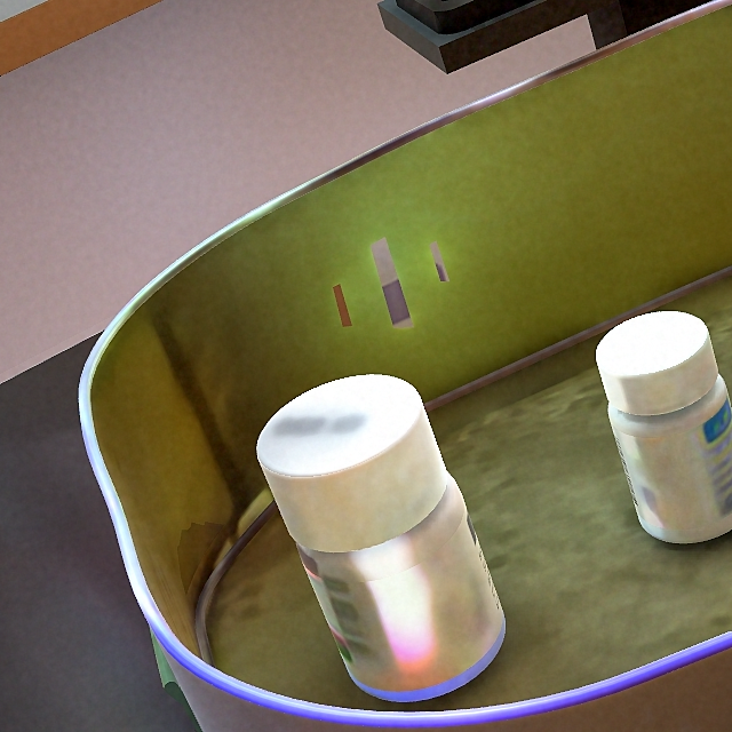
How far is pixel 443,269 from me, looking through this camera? about 17.5 inches
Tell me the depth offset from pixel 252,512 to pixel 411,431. about -3.9 inches
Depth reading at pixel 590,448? about 16.4 inches
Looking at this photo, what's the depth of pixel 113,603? about 17.1 inches
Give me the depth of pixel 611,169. about 17.6 inches
